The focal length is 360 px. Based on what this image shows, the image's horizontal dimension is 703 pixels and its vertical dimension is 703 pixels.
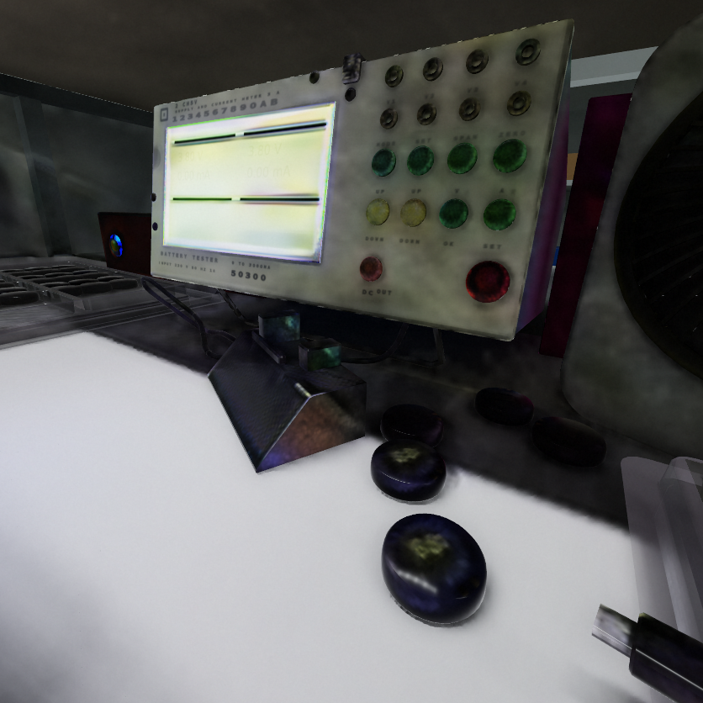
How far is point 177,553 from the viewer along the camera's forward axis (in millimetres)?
120

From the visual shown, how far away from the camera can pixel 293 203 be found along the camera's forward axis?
0.709 feet

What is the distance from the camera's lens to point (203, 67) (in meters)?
0.62

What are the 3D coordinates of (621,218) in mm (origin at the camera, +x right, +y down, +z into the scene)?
(134, -67, 172)

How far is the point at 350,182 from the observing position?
0.639ft

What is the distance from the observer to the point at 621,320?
0.593 feet

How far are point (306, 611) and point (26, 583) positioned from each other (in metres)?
0.08

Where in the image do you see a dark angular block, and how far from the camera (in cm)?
(304, 413), 15.8 cm

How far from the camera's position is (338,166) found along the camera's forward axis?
0.647ft

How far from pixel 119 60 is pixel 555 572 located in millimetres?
897

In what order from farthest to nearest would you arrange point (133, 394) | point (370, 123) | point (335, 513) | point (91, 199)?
point (91, 199) > point (133, 394) > point (370, 123) > point (335, 513)

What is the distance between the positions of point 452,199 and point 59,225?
987 mm

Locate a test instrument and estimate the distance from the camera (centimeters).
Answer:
[377,163], 18.3 centimeters

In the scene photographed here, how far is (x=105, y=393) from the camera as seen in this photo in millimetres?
218

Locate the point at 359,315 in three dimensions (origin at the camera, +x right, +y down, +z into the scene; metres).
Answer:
(0.009, -0.042, 0.399)

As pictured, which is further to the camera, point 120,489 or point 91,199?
point 91,199

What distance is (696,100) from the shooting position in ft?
0.48

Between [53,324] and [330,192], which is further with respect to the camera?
[53,324]

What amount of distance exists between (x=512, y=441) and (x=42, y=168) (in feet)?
3.43
